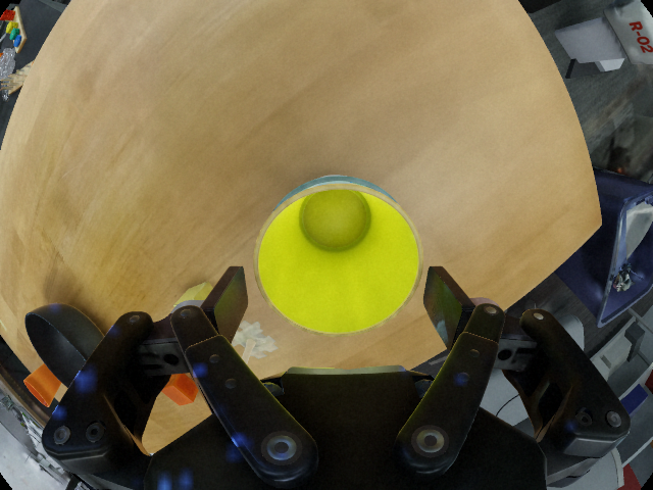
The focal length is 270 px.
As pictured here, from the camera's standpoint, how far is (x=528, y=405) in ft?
0.204

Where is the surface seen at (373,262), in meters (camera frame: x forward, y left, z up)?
(0.170, -0.030, -0.011)

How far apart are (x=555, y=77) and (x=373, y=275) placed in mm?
260

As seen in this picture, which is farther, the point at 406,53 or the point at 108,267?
the point at 108,267

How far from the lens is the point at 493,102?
17.8cm

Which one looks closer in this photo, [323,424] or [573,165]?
[323,424]

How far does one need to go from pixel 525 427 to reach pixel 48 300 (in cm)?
150.4

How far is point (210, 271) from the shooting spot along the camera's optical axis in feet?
0.783

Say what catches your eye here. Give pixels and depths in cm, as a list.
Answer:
- yellow cup (373, 260): 17.1 cm

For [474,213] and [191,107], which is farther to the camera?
[474,213]

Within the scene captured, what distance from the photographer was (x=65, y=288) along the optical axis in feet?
0.836

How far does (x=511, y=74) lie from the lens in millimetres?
166

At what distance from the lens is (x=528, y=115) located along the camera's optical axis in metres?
0.179

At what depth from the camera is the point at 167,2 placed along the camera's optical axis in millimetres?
142

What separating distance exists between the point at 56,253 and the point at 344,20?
0.415 m

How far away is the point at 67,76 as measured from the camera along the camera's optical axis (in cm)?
15.5

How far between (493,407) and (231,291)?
3.121 feet

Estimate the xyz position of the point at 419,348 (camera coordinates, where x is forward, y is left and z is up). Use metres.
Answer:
(0.274, -0.102, -0.114)
